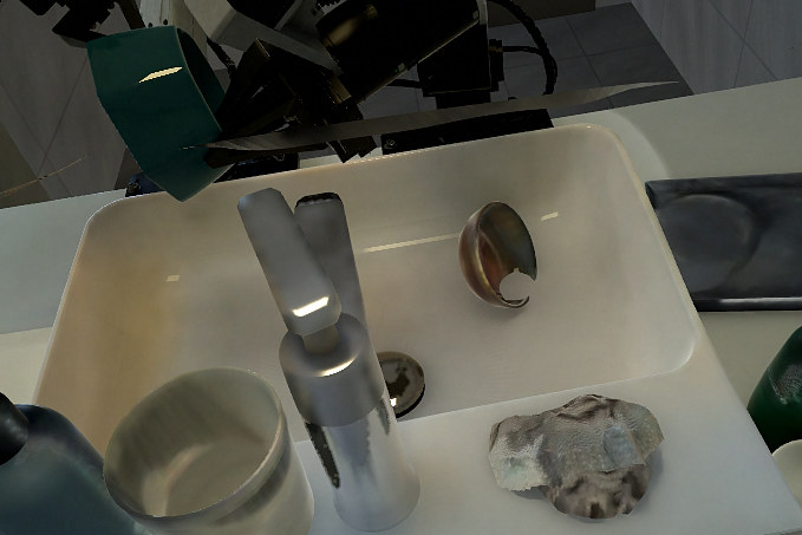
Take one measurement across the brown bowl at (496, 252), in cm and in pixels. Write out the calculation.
Physical span ≈ 9.4 cm
Edge pixels: (497, 200), (497, 306)
Apparent span = 306 - 200 = 106 px
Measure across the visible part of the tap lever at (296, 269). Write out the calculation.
Physical span ≈ 2.5 cm
Edge pixels: (268, 283), (318, 259)
Apparent span = √((318 - 268)² + (283 - 259)²) = 55 px
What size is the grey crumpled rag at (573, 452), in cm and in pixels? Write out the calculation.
Physical span ≈ 10.1 cm
Edge pixels: (488, 435), (653, 468)
Apparent span = √((653 - 488)² + (468 - 435)²) = 168 px
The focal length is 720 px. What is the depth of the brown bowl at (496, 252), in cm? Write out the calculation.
Distance from the camera = focal length × physical span / apparent span = 720 × 9.4 / 106 = 63.8 cm
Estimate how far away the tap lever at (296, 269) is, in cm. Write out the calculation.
Distance from the camera = focal length × physical span / apparent span = 720 × 2.5 / 55 = 32.7 cm
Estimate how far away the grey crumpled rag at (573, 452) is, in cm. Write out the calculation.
Distance from the camera = focal length × physical span / apparent span = 720 × 10.1 / 168 = 43.3 cm
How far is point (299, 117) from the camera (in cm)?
46.1
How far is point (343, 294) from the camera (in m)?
0.372
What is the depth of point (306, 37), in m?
0.427
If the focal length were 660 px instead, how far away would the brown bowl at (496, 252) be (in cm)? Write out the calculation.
Distance from the camera = focal length × physical span / apparent span = 660 × 9.4 / 106 = 58.5 cm
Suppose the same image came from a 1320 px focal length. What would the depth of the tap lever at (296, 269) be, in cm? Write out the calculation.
Distance from the camera = focal length × physical span / apparent span = 1320 × 2.5 / 55 = 60.0 cm
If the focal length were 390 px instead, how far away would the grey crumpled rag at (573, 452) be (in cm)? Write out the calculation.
Distance from the camera = focal length × physical span / apparent span = 390 × 10.1 / 168 = 23.4 cm
